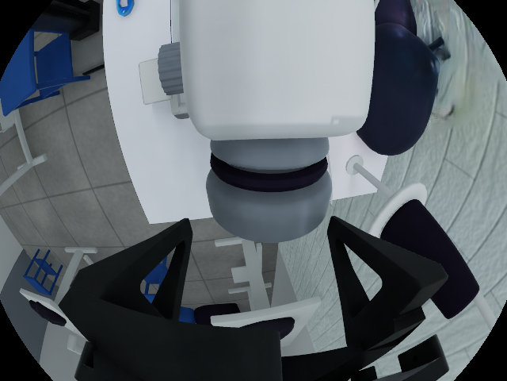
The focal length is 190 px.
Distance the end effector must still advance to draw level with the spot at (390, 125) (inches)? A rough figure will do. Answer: 6 in in the pointing direction.
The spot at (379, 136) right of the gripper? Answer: Yes.
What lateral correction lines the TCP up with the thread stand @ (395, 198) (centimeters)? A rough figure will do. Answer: Roughly 12 cm right.
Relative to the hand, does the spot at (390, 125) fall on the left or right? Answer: Right, as far as I can tell.
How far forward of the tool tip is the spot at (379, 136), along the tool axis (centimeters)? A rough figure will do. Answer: Still 17 cm.
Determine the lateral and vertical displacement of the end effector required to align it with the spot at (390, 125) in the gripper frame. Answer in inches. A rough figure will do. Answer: Move 8 in right and 2 in up.
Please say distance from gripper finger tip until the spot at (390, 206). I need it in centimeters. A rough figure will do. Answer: Looks like 11 cm.
